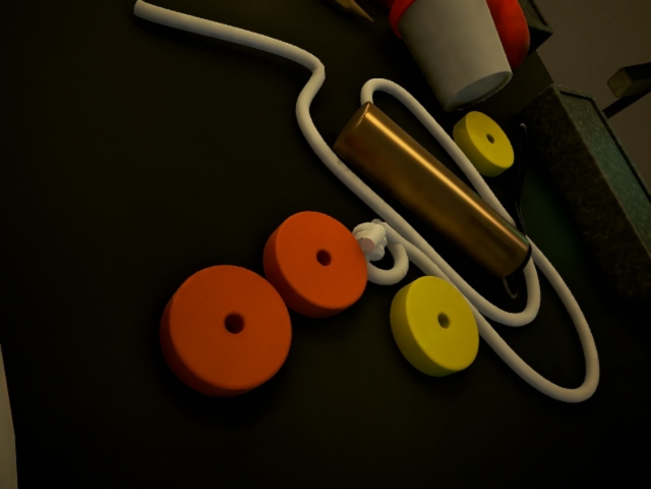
The gold cylinder at 468,231: how much farther than the orange disc at 316,256? Answer: 34 mm
The rectangular block at 612,215: how much farther than the yellow disc at 436,320? Answer: 87 mm
The white tapered container at 469,53: how much farther than the white cord at 368,235? Answer: 68 mm
depth of the point at 267,488 Answer: 132 mm
The point at 608,226: less than 500 mm from camera? Answer: yes
